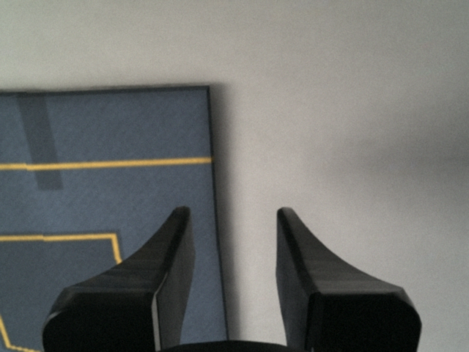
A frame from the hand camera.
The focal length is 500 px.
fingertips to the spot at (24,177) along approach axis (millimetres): 34
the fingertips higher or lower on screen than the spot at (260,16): lower
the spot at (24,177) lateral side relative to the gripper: left
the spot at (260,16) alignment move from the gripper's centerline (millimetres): 10 right and 68 up
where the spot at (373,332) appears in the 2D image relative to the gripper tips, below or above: below
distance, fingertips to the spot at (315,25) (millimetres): 82
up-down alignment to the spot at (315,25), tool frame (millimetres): 65 up
